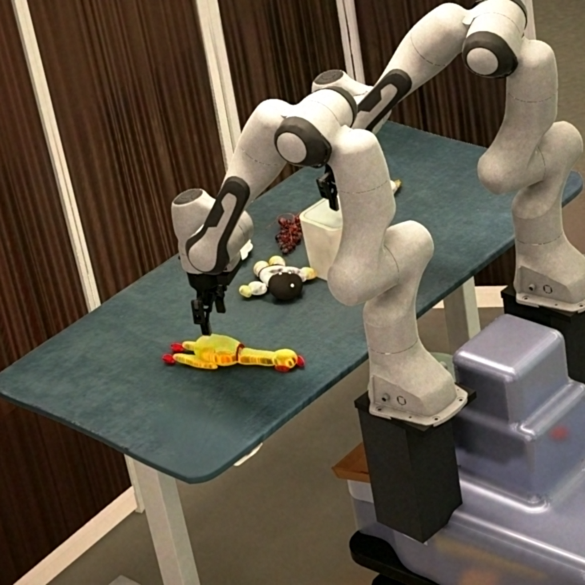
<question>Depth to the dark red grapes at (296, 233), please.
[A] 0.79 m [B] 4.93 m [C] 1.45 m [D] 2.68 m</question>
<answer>[B]</answer>
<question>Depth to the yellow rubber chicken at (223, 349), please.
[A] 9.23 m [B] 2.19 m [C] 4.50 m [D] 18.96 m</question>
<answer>[C]</answer>
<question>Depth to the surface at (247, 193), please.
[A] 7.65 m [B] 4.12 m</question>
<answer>[B]</answer>
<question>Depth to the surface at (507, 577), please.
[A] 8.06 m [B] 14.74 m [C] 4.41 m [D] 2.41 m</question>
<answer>[C]</answer>
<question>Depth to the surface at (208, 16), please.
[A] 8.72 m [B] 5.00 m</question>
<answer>[B]</answer>
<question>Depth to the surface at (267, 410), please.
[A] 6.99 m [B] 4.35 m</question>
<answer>[B]</answer>
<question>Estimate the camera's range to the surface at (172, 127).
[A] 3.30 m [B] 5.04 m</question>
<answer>[B]</answer>
